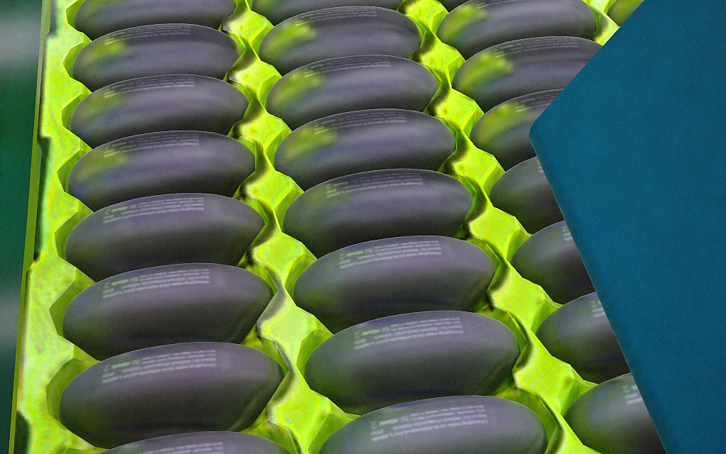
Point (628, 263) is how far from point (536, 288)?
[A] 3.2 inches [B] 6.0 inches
[B] 6.0 inches
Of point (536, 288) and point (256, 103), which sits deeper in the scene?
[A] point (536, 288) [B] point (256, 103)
[B] point (256, 103)
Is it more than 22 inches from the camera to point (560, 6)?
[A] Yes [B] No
[B] No
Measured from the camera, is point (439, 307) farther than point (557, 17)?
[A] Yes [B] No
[B] No
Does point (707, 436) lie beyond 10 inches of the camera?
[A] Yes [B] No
[B] No
